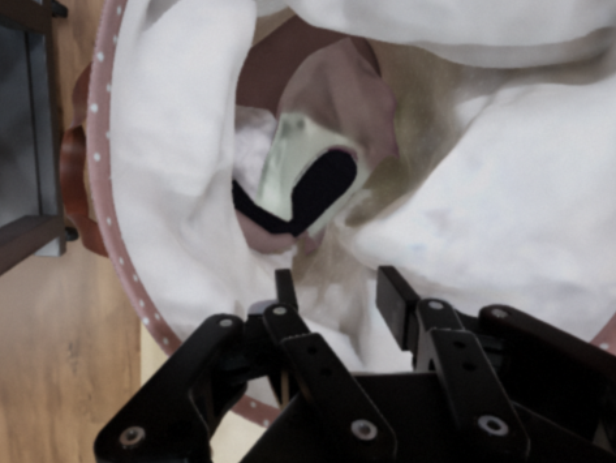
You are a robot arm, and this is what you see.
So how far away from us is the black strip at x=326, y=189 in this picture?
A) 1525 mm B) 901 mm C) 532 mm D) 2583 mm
C) 532 mm
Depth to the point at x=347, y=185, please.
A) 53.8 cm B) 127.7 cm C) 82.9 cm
A) 53.8 cm
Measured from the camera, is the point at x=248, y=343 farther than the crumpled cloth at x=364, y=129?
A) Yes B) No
B) No
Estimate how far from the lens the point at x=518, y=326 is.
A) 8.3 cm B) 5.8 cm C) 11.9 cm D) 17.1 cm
C) 11.9 cm
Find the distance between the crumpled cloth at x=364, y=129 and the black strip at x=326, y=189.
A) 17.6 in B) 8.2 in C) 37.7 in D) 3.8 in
D) 3.8 in
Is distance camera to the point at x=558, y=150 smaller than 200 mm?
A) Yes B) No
B) No
